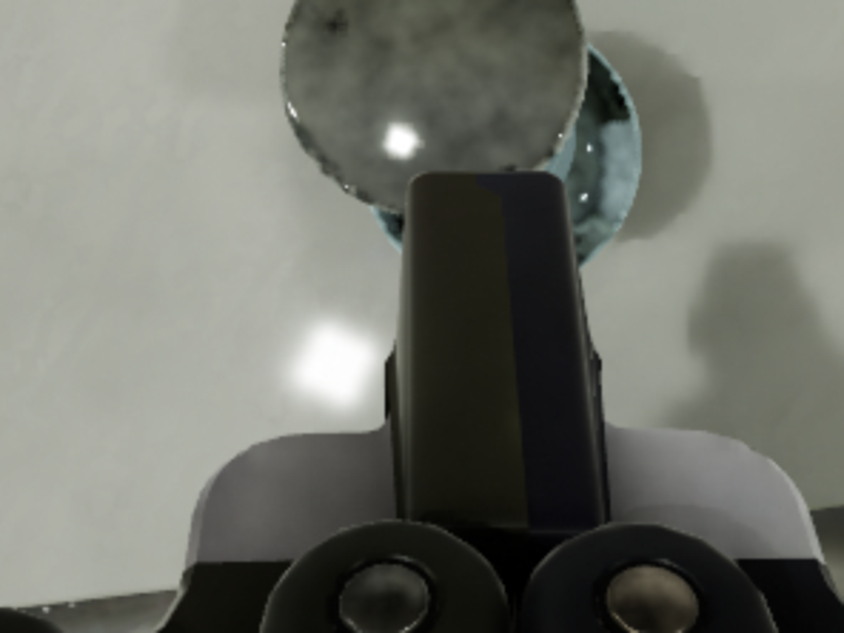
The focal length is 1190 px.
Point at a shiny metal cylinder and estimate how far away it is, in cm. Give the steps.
Location: (434, 18)
Opposite edges: (281, 91), (584, 26)
Size in pixels = √((584 - 281)² + (91 - 26)²) = 310 px
True size ≈ 3.8 cm
Depth = focal length · true size / size in pixels = 1190 · 3.8 / 310 = 14.6 cm
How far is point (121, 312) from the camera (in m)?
0.227
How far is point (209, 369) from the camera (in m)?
0.223
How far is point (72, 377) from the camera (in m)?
0.226
